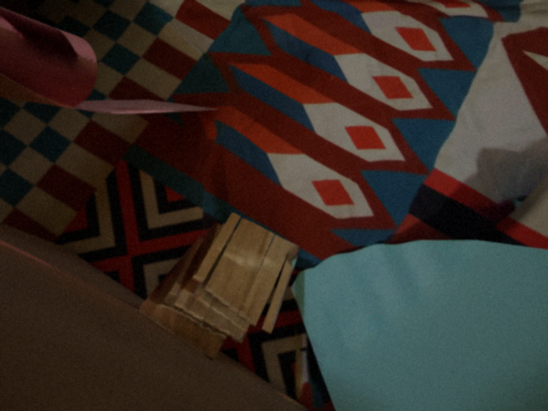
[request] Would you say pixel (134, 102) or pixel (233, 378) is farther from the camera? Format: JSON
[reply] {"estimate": "pixel (134, 102)"}
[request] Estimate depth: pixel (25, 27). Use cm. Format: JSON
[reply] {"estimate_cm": 40.2}
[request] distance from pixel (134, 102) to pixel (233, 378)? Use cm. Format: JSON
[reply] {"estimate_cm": 32.7}
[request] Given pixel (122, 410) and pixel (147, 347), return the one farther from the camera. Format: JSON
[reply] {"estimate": "pixel (147, 347)"}
